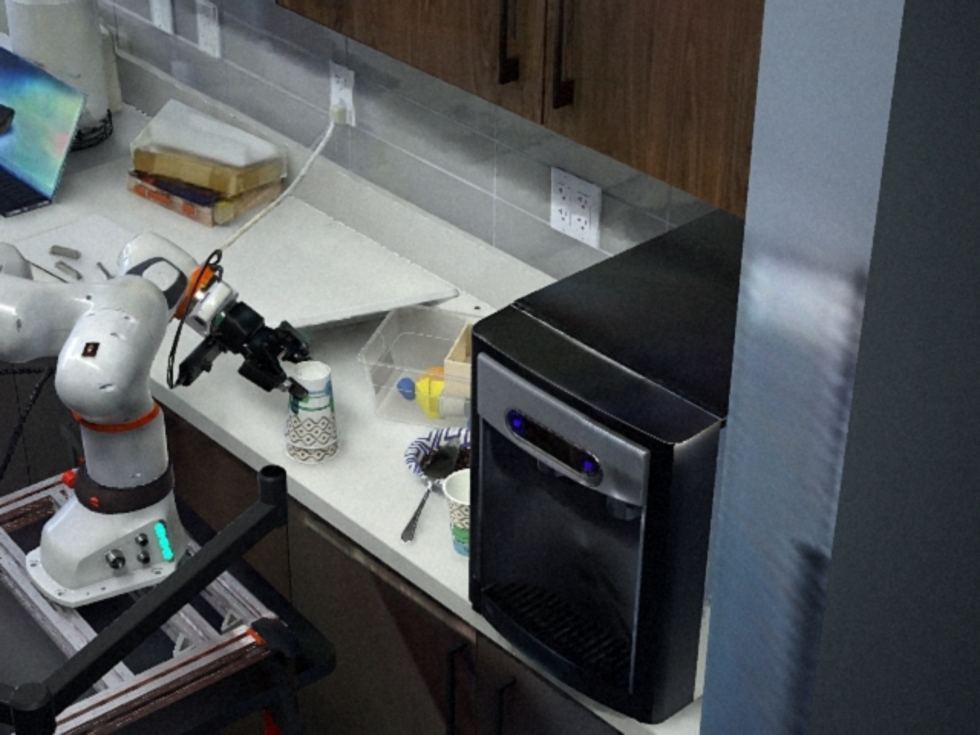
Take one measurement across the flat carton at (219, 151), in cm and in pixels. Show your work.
Real size ~ 30.9 cm
Endpoints: (142, 131), (285, 169)
Size in the image = sqrt((285 - 142)**2 + (169 - 131)**2) = 148 px
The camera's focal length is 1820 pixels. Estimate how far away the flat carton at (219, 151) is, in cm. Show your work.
Depth = focal length * real size / size in the image = 1820 * 30.9 / 148 = 380.0 cm
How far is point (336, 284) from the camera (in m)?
3.327
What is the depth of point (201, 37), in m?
3.702
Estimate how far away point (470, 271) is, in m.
3.271
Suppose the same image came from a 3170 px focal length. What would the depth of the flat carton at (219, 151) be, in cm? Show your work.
Depth = focal length * real size / size in the image = 3170 * 30.9 / 148 = 661.8 cm
